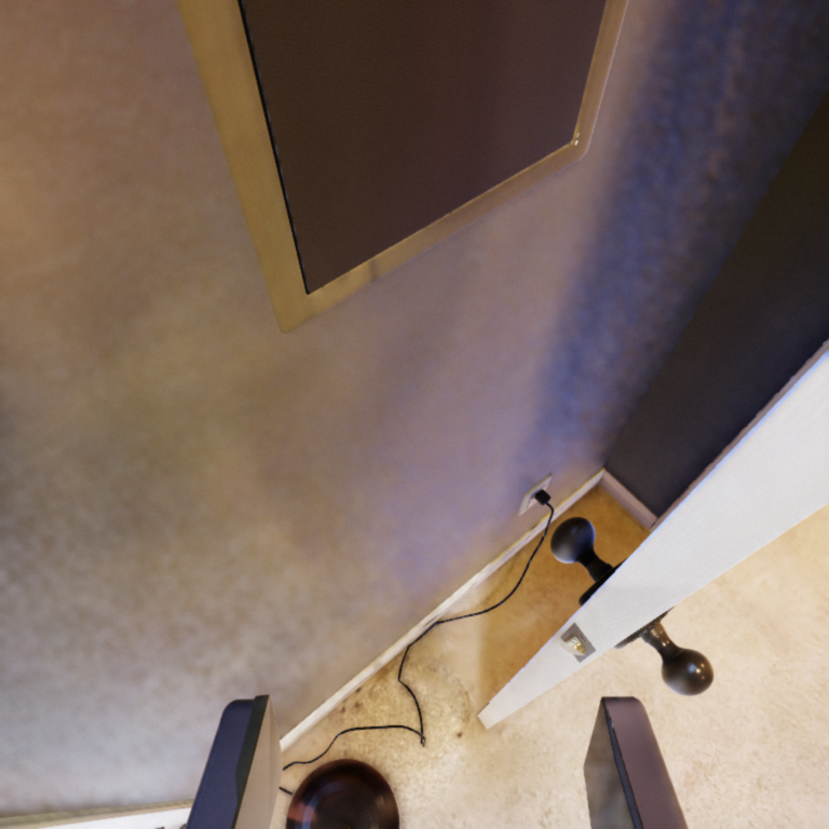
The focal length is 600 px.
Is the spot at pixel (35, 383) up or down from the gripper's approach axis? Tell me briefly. Go down.
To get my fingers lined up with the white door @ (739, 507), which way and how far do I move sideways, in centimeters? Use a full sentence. To line the gripper up with the white door @ (739, 507), it needs to move 13.0 cm to the right.
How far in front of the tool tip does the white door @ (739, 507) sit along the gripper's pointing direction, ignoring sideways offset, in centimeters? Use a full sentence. In the pointing direction, the distance still to close between the jaws and the white door @ (739, 507) is 13.1 cm.
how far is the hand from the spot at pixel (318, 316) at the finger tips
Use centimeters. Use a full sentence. The gap from the gripper tips to the spot at pixel (318, 316) is around 28.6 cm.
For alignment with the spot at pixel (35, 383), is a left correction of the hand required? Yes
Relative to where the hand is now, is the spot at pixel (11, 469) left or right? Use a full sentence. With respect to the fingers, the spot at pixel (11, 469) is located on the left.
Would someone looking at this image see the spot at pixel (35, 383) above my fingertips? Yes.
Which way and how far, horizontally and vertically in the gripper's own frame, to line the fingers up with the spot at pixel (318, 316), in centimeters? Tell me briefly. You'd move 6.0 cm to the left and 3.0 cm down.
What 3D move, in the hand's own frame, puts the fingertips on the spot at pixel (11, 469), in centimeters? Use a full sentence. Shift 19.6 cm to the left, 6.9 cm down and 17.4 cm forward.
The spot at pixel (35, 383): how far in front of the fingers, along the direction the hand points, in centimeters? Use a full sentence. The axial distance from the jaws to the spot at pixel (35, 383) is 17.2 cm.
